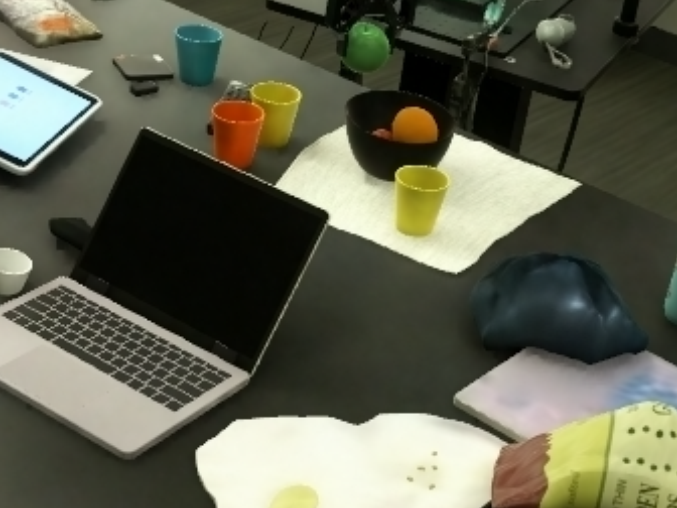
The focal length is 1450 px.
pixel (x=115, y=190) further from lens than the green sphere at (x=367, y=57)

No.

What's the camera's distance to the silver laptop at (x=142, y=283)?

Close to 1.82 metres.

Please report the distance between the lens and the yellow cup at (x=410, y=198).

Around 2.04 metres.

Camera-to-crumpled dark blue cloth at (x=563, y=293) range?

Its depth is about 1.81 metres.

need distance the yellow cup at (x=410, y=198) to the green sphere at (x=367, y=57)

About 0.26 metres, straight-line.

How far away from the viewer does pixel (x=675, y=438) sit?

About 1.53 metres.

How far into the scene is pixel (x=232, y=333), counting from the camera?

It's about 1.75 metres away.

